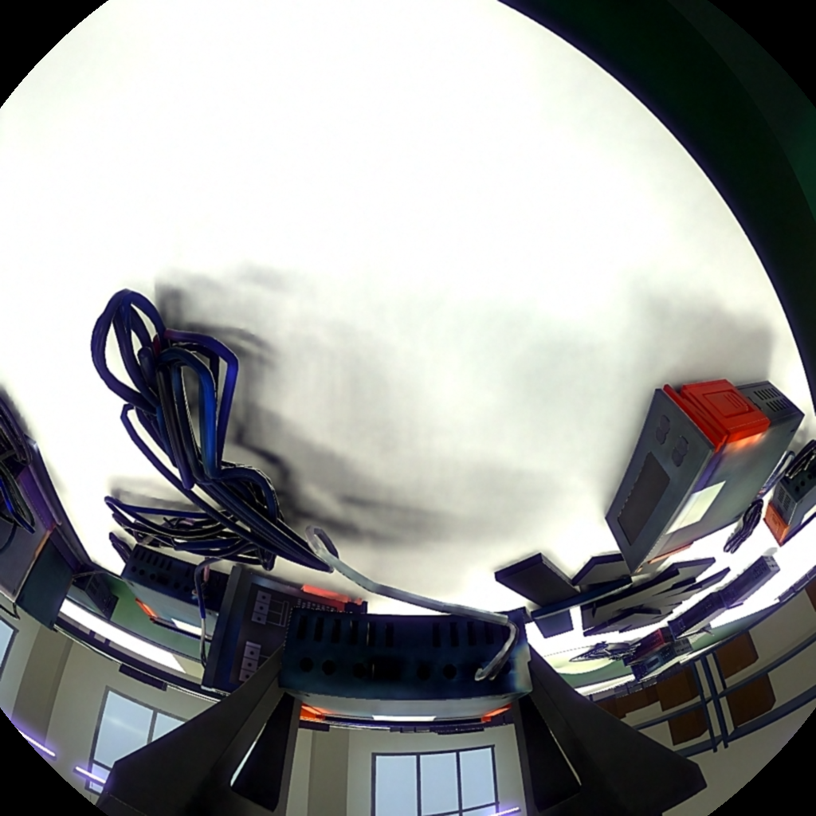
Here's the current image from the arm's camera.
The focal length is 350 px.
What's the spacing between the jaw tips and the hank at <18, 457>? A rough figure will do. 23cm.
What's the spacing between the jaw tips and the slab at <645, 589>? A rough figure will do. 21cm.
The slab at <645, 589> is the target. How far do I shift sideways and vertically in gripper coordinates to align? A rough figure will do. Right by 18cm and down by 8cm.
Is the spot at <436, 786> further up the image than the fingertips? No.
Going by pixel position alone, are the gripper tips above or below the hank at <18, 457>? Below.
